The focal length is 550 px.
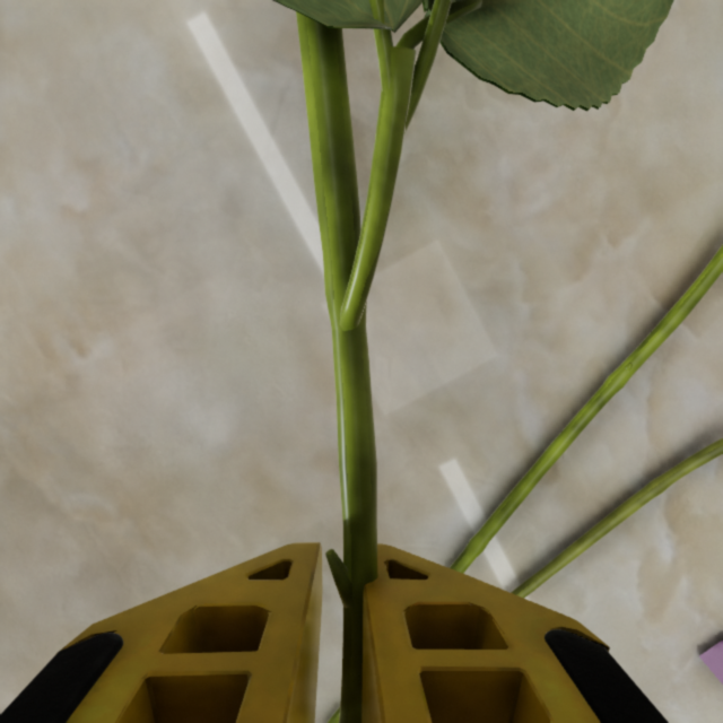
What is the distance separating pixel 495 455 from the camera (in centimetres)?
19.9

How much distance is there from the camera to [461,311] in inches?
7.48

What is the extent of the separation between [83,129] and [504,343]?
0.16 meters

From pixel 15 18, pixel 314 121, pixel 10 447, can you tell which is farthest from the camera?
pixel 10 447

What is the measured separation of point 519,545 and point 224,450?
0.376ft

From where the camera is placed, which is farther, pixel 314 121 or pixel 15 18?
pixel 15 18

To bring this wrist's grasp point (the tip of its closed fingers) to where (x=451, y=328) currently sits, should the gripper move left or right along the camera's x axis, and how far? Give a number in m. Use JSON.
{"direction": "right", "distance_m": 0.035}

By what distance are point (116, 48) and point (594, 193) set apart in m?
0.16

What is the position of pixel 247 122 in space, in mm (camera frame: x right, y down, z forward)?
(-37, -78, 179)

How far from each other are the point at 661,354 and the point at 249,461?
0.15 m

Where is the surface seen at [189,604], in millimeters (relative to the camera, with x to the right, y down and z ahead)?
(-21, 30, 67)

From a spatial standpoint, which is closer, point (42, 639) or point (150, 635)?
point (150, 635)

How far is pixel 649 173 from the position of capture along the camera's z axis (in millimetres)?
182

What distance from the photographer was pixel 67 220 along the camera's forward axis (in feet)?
0.61

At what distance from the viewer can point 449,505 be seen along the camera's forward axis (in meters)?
0.20

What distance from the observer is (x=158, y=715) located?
5.7cm

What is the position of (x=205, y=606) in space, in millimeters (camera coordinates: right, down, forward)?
(-19, 30, 68)

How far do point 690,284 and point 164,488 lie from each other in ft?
0.65

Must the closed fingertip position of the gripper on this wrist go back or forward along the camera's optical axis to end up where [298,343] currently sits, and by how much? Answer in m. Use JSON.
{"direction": "forward", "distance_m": 0.100}

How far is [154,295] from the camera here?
0.622 feet

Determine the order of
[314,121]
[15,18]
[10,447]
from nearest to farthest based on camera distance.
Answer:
[314,121], [15,18], [10,447]

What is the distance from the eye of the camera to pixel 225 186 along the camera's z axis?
0.601 ft

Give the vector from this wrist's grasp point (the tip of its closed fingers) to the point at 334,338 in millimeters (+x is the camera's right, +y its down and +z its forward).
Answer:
(0, -38, -25)

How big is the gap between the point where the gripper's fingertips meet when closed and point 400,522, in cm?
11.6

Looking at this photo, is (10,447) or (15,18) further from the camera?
(10,447)

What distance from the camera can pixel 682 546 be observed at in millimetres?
205
